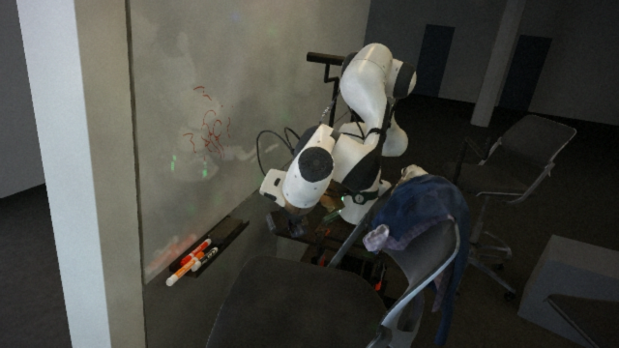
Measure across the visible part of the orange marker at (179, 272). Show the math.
Real span: about 10.1 cm
Edges: (166, 285), (196, 258)
Span in pixels = sqrt((196 - 166)^2 + (285 - 258)^2) = 40 px
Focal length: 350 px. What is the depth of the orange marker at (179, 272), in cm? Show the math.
Distance = focal length * real span / span in pixels = 350 * 10.1 / 40 = 88.4 cm
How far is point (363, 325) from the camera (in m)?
1.02
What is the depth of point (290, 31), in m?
1.37
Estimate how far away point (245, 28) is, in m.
1.01
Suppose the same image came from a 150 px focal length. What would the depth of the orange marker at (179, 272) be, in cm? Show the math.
Distance = focal length * real span / span in pixels = 150 * 10.1 / 40 = 37.9 cm
